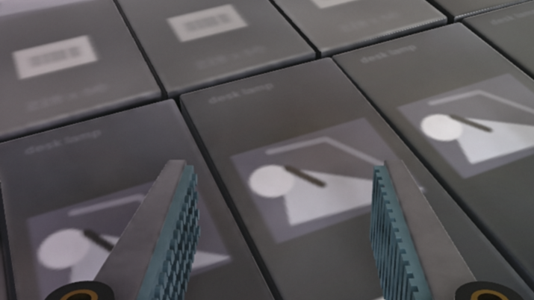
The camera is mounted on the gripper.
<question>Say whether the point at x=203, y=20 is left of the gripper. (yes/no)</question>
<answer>yes</answer>
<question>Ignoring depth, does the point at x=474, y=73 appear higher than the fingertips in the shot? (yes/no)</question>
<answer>Yes.</answer>
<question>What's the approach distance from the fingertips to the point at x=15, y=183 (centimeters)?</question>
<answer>About 5.9 cm along the axis.</answer>
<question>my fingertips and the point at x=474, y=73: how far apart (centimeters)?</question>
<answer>15.0 cm in a straight line.</answer>
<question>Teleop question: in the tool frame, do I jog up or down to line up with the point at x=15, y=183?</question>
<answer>Move down.</answer>
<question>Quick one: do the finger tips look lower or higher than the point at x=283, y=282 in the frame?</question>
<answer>In the frame, the finger tips appear higher than the point at x=283, y=282.</answer>
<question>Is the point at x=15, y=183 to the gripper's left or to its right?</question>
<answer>I'd say left.</answer>
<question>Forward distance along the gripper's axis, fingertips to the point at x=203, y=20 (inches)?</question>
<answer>Still 6.6 in.</answer>
